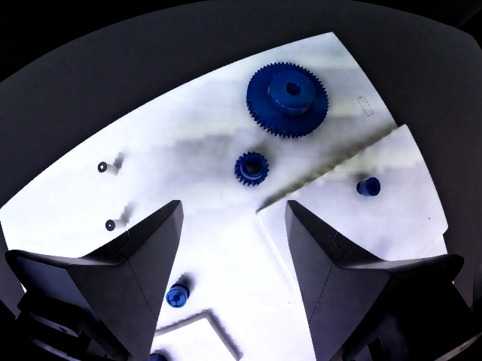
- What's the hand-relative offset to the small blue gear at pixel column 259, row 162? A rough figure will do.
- 1 in to the right, 0 in up and 2 in forward
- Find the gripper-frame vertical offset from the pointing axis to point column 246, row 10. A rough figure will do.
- 5 in up
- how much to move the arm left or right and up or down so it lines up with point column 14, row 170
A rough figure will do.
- 9 in to the left and 0 in up
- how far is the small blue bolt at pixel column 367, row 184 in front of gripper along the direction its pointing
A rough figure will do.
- approximately 1 in
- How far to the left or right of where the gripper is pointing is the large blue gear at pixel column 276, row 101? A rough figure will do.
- 1 in to the right
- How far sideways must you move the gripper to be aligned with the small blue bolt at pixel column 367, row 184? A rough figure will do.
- 3 in to the right
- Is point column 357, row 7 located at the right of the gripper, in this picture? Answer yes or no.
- yes
